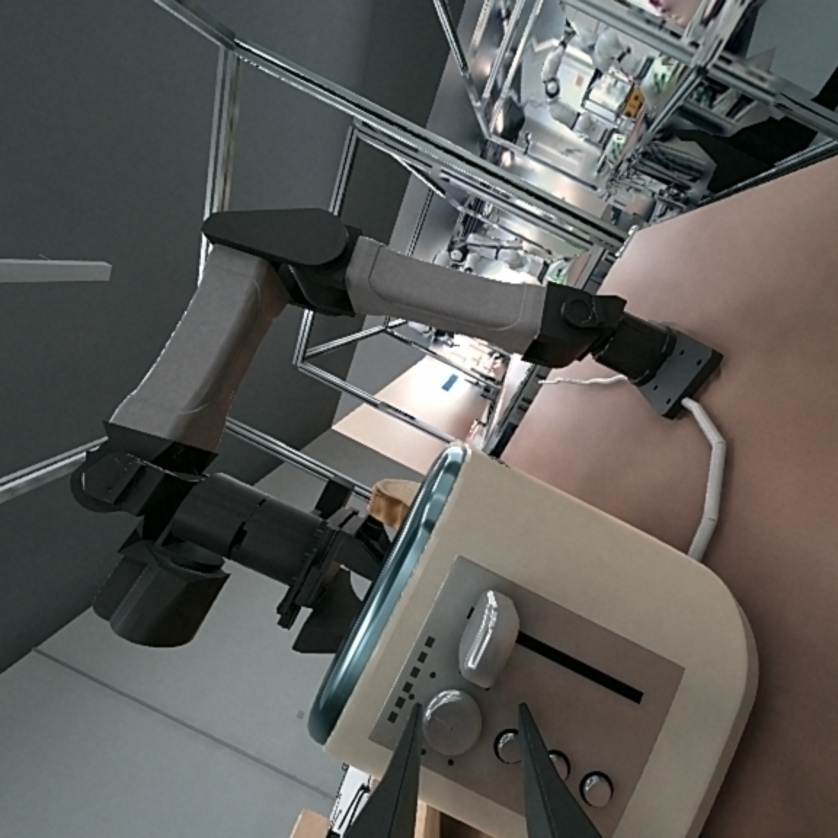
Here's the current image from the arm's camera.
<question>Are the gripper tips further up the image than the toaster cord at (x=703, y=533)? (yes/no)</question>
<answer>no</answer>
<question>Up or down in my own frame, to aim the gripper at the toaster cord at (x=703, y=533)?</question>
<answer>up</answer>
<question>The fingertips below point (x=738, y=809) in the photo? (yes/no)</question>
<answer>no</answer>
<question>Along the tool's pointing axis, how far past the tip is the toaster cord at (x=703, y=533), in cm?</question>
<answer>approx. 9.3 centimeters</answer>
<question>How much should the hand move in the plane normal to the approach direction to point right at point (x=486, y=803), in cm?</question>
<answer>right 0.7 centimeters; down 4.5 centimeters</answer>
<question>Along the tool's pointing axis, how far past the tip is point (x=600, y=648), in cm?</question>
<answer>approx. 1.6 centimeters</answer>
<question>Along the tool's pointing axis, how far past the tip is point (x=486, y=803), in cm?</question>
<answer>approx. 1.6 centimeters</answer>
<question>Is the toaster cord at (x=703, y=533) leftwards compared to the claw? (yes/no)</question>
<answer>no</answer>
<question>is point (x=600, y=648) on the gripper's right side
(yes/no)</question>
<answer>yes</answer>
